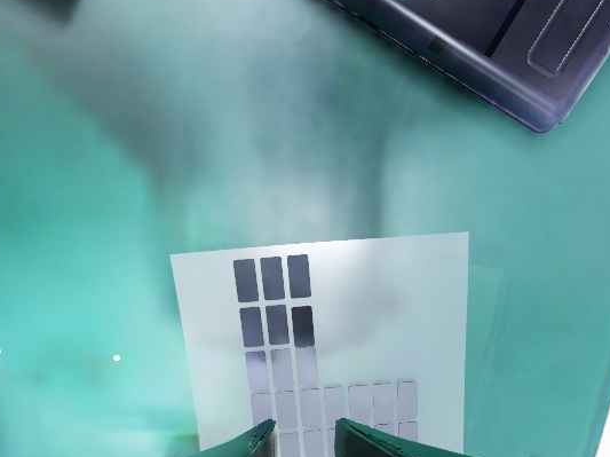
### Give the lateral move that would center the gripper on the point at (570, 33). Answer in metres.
For the fingers to line up with the point at (570, 33), the hand should shift 0.082 m right.

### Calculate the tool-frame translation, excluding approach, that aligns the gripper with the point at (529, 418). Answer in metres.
The sideways and vertical offset from the gripper's axis to the point at (529, 418) is 0.104 m right and 0.042 m down.

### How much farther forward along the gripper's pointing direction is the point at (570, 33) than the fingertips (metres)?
Moving straight along its axis, the tool tip reaches the level of the point at (570, 33) after 0.027 m.

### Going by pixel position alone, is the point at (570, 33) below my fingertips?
No.

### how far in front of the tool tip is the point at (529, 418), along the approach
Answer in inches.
Ignoring sideways offset, the point at (529, 418) is ahead of the fingertips along the tool axis by 1.5 in.

